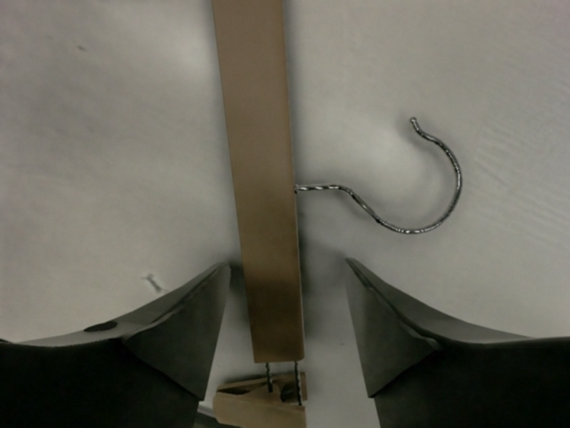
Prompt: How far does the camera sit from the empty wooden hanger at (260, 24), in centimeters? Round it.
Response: Depth: 11 centimeters.

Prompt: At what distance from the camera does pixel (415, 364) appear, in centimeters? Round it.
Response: I'd estimate 7 centimeters.

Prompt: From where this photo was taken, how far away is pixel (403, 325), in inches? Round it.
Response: 3 inches, roughly.

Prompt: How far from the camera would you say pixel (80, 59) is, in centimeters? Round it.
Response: Approximately 13 centimeters.

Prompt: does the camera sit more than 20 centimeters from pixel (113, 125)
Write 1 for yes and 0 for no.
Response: 0

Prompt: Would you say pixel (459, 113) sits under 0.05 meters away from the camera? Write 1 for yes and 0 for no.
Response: 0

